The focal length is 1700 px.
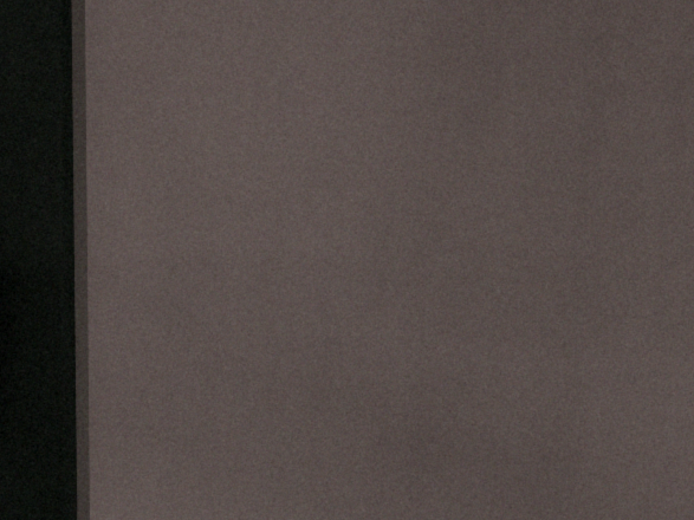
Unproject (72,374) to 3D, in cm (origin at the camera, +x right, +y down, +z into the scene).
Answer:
(-2.1, 0.9, 12.9)

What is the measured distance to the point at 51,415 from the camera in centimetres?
12.9

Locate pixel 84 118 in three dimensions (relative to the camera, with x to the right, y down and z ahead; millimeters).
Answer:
(-20, -11, 130)

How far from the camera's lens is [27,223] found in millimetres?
125

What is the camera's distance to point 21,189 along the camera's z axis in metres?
0.125

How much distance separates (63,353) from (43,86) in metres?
0.020

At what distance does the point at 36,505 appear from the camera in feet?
0.429

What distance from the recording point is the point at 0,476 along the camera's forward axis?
13.0 centimetres

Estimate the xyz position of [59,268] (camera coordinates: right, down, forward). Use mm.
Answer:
(-21, 1, 126)

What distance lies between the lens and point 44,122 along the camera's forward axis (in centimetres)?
12.3

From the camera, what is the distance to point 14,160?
0.124m

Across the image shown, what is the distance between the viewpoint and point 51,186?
0.409 feet

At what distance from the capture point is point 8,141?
0.406 feet

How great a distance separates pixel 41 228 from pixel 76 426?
16 millimetres

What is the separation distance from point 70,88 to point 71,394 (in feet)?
0.077
